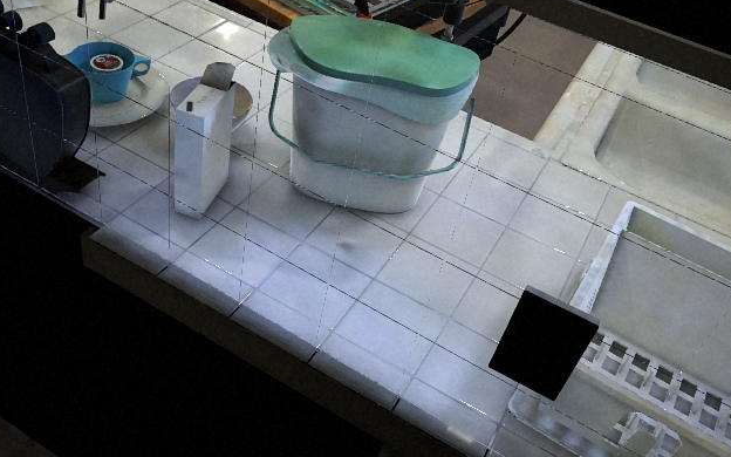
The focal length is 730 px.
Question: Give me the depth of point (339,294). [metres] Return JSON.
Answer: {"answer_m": 0.945}

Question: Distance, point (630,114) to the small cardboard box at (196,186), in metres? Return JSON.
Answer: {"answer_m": 1.005}

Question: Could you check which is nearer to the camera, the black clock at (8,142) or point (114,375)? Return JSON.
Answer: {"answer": "black clock at (8,142)"}

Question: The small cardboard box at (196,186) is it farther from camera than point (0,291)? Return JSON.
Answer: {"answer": false}

